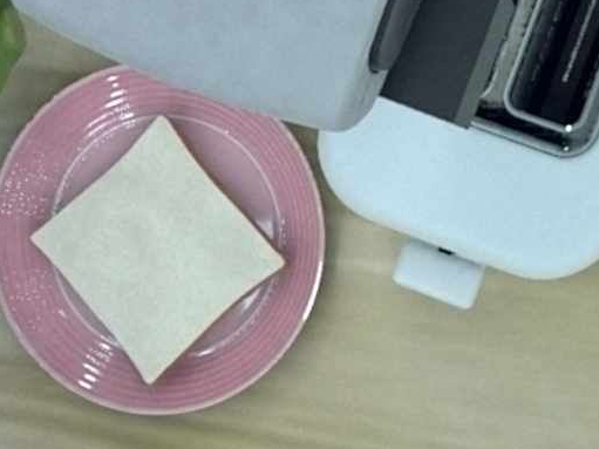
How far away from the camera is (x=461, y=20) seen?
8.23 inches

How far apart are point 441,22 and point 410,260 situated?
33.3 cm

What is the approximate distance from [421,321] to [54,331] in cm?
20.7

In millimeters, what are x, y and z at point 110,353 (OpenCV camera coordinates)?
(-106, 72, 701)

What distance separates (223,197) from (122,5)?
1.534ft

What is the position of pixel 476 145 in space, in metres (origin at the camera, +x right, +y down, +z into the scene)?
(0.072, -0.032, 0.497)

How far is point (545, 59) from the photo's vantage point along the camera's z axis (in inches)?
24.50

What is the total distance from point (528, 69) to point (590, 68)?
0.082m

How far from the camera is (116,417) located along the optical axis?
0.709m

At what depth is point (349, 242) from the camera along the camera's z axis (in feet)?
2.209

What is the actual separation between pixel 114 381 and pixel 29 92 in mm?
174

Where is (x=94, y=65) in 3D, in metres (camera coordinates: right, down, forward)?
(-0.117, -0.091, 0.707)

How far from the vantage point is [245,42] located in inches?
7.59

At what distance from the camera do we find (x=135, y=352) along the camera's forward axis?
2.216 feet

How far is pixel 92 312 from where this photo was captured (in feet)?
2.313

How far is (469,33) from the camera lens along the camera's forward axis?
0.685 ft

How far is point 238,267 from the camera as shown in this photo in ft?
2.168
